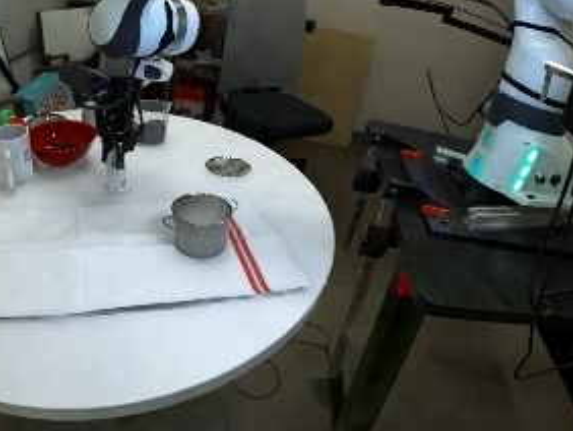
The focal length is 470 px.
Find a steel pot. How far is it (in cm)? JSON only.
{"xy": [204, 214], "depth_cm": 77.0}
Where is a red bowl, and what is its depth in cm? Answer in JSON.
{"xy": [53, 129], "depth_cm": 89.7}
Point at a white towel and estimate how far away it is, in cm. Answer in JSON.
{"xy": [57, 240], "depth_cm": 65.6}
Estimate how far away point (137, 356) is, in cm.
52.8
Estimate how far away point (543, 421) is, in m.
1.442
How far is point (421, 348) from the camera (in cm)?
167.6
